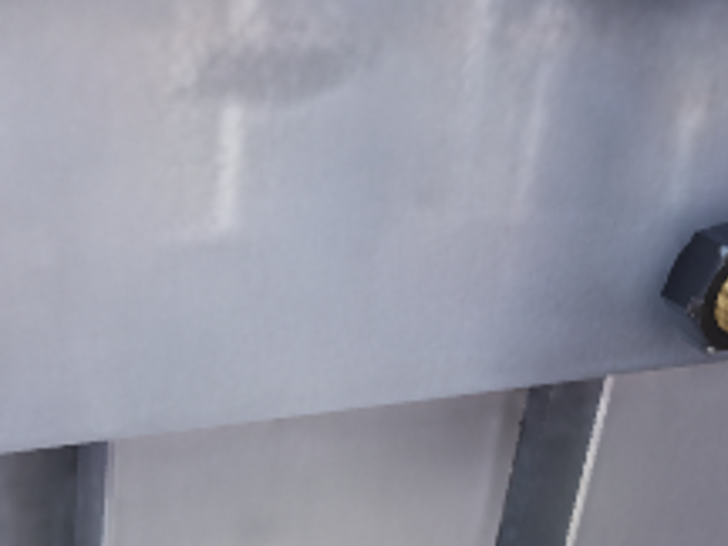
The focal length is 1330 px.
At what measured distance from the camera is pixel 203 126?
0.543ft

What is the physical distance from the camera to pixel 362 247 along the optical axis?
0.602 ft

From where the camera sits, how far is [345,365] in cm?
19.0

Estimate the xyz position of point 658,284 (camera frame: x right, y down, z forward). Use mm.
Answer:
(46, 2, 213)

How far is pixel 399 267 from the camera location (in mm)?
188

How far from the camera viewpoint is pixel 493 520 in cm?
25.6

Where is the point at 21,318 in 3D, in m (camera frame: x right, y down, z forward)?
(-0.043, 0.006, 0.164)

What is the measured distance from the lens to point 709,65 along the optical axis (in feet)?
0.657

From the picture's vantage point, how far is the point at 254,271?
6.96 inches

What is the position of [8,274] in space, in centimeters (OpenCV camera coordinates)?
(-4.3, 0.0, 16.1)

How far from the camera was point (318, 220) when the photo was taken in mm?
179

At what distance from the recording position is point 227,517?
225mm
